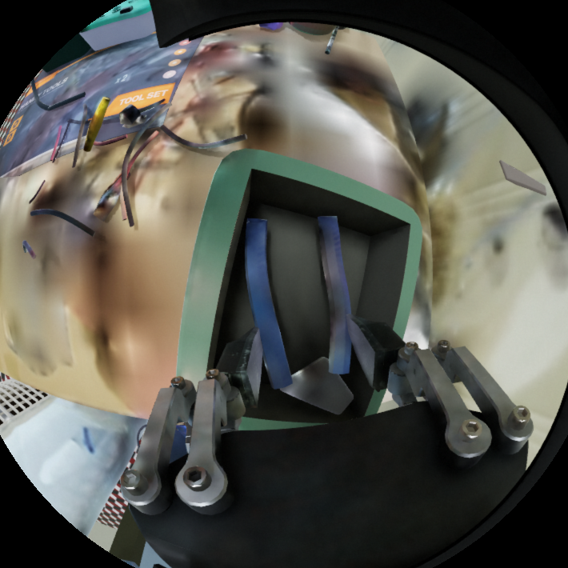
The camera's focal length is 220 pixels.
Operator: Camera distance of the blue handled pliers at [311, 389]?
Robot: Around 5.0 inches.
Operator: So how much further back is the surface at [397, 263] than the surface at [476, 412], then?
Robot: Around 4.0 inches.
Operator: Report the depth value at the surface at [448, 417].
Robot: Around 1.3 inches.
Operator: Which one is closer up, the surface at [440, 477] or the surface at [251, 224]?
Robot: The surface at [440, 477].
